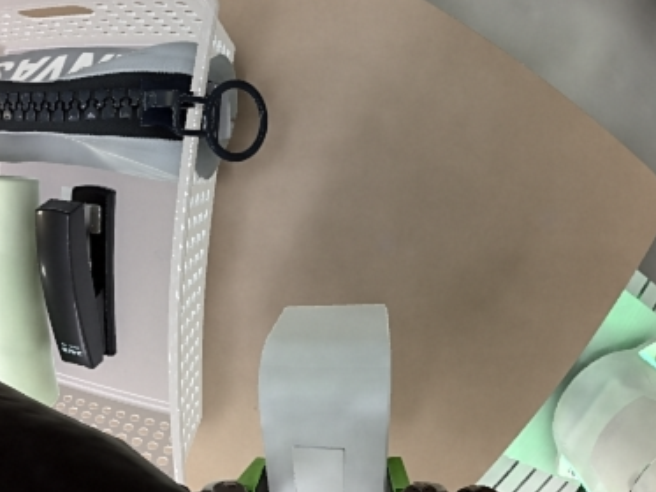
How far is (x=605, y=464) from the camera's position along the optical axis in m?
0.321

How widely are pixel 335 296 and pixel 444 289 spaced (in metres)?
0.070

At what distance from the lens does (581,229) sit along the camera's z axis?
0.272 meters

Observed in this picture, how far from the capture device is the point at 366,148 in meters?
0.271

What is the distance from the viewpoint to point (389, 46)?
25.8cm

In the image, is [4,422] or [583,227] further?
[583,227]

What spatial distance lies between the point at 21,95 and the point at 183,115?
0.277 feet

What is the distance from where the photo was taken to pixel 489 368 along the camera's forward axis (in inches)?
11.60

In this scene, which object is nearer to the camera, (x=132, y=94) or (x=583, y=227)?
(x=132, y=94)

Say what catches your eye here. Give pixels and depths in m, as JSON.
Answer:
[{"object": "grey pencil case", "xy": [143, 86], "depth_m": 0.189}, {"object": "black stapler", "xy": [78, 267], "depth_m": 0.249}, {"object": "white rounded box", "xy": [315, 394], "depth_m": 0.154}]

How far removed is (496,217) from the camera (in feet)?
0.901

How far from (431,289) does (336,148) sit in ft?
0.351

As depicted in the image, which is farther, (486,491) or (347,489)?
(347,489)

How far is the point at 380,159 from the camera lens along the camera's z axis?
272 mm

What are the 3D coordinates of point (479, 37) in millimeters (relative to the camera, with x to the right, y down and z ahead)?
(93, -130, 253)

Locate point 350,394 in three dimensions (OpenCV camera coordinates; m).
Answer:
(0.008, 0.051, 0.153)

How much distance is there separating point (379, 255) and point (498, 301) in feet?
0.282

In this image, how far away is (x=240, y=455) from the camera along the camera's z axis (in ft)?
1.050
